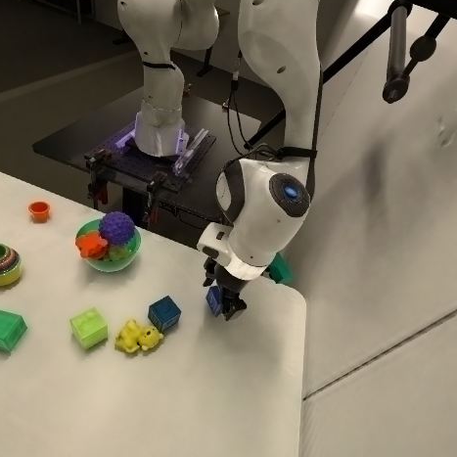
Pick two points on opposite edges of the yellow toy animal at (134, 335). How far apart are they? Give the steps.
Actual span ≈ 8.1 cm
Edges: (120, 329), (154, 345)
Span in the image = √((154 - 120)² + (345 - 329)²) = 38 px
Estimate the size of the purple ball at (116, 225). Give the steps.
Actual span ≈ 8.0 cm
Edges: (116, 211), (116, 245)
Span in the image = 245 - 211 = 34 px
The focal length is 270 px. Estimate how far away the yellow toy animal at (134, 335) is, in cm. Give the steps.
Depth = focal length · actual span / span in the image = 270 · 8.1 / 38 = 57.6 cm
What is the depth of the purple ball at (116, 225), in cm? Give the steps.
Depth = focal length · actual span / span in the image = 270 · 8.0 / 34 = 63.5 cm
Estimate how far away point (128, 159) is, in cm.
86.8
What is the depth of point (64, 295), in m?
0.646
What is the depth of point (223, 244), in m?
0.476
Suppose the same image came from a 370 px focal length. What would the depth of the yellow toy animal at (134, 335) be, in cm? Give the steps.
Depth = focal length · actual span / span in the image = 370 · 8.1 / 38 = 78.9 cm
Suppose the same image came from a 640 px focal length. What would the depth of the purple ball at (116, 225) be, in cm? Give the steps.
Depth = focal length · actual span / span in the image = 640 · 8.0 / 34 = 150.6 cm
